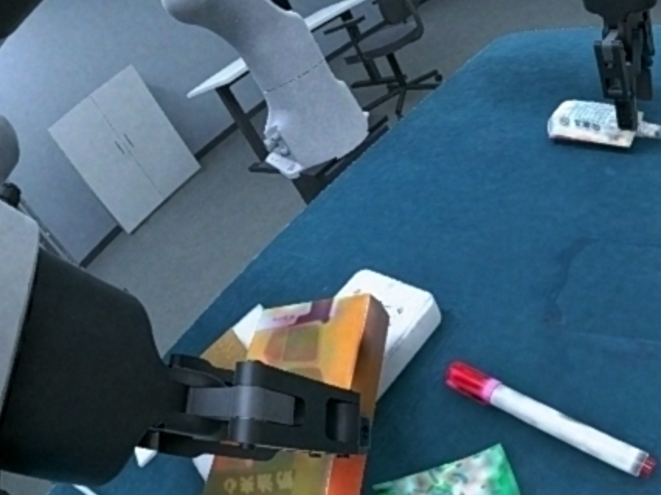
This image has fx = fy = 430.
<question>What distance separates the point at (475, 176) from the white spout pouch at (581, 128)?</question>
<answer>Just about 13.1 cm.</answer>
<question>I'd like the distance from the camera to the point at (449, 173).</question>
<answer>Looks like 48.1 cm.</answer>
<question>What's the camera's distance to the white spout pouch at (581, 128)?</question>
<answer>It's about 38.8 cm away.</answer>
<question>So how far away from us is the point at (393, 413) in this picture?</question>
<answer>Somewhere near 28.7 cm.</answer>
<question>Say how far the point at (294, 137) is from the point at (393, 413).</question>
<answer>It comes to 46.8 cm.</answer>
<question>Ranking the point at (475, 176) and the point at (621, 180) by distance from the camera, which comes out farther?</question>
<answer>The point at (475, 176) is the more distant one.</answer>
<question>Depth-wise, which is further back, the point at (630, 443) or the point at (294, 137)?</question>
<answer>The point at (294, 137) is the farther one.</answer>
